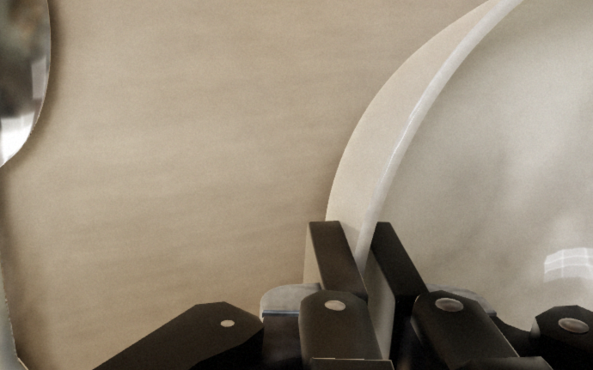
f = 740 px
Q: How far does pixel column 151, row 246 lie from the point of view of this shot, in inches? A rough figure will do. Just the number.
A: 8
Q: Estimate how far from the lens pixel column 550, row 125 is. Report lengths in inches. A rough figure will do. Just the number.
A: 9
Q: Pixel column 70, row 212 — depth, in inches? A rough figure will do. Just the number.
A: 8
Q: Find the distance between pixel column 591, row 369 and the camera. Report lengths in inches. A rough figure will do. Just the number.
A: 5
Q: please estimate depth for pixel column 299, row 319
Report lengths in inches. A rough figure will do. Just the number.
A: 5
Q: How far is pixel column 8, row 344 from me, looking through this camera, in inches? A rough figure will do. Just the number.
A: 7
